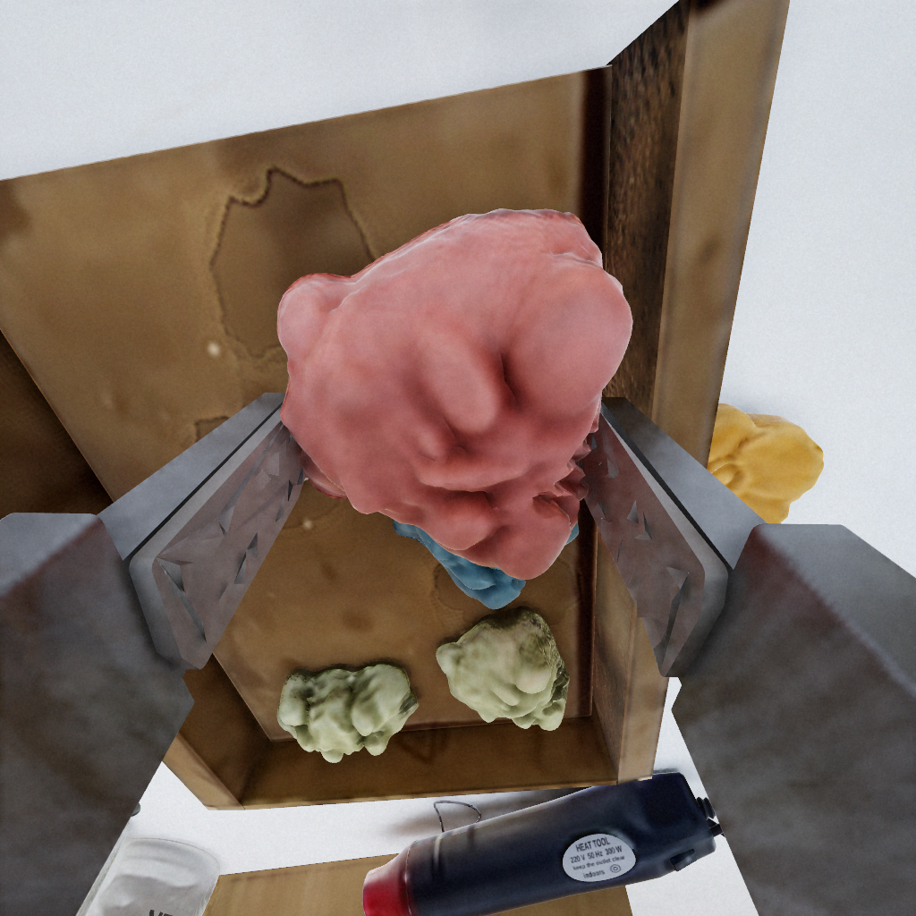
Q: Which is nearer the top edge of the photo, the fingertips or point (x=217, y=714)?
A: the fingertips
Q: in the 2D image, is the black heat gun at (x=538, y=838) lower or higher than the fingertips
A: lower
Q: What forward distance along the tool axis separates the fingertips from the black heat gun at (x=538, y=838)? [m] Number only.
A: 0.046
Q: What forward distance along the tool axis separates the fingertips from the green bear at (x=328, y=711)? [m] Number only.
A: 0.024
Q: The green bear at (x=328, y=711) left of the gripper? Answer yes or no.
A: yes
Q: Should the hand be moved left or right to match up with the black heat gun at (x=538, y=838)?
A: right
